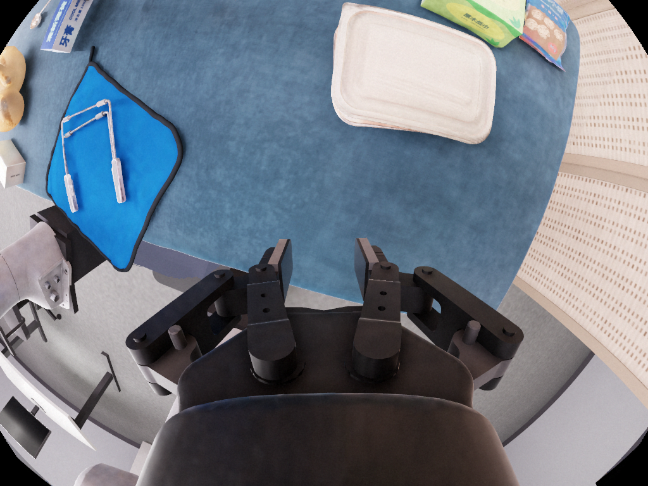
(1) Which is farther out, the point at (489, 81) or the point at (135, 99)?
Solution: The point at (135, 99).
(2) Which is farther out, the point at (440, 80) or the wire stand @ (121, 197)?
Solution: The wire stand @ (121, 197).
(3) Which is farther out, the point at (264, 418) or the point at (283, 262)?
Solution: The point at (283, 262).
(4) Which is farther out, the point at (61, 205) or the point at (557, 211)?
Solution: The point at (557, 211).
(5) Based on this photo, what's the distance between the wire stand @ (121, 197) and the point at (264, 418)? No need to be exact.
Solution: 43 centimeters.
